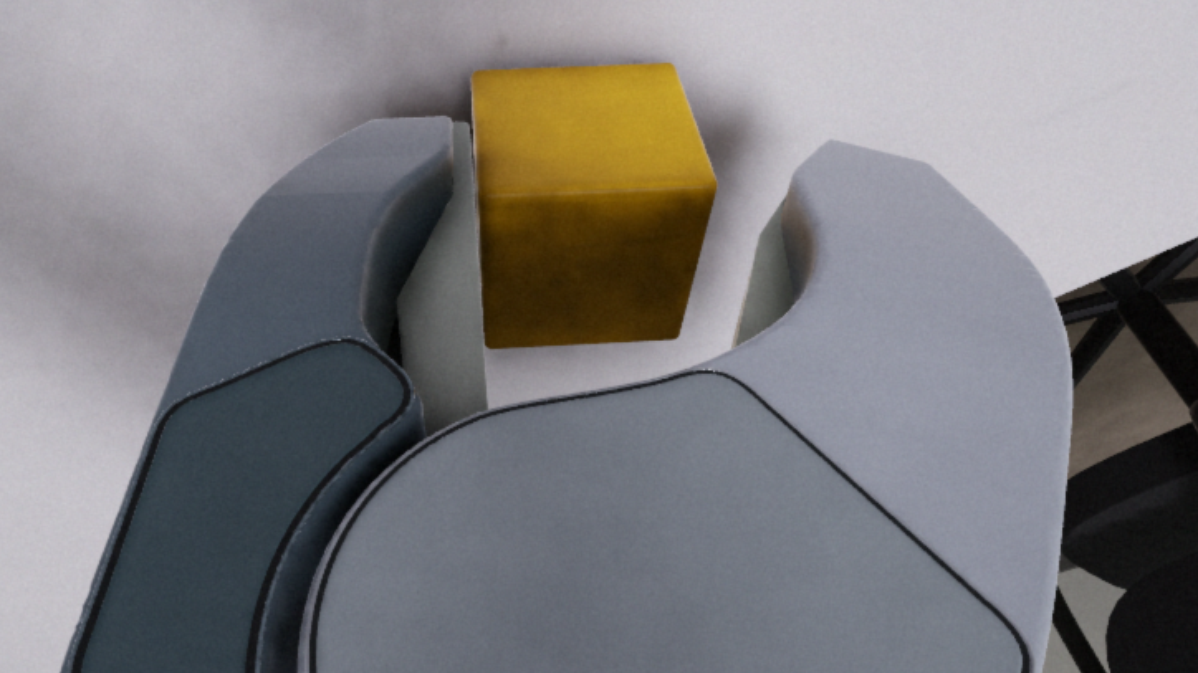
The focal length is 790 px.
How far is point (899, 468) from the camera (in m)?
0.062
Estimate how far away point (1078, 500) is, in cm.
99.4
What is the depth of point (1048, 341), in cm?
7.4
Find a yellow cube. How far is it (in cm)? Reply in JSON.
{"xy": [604, 174], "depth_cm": 13.4}
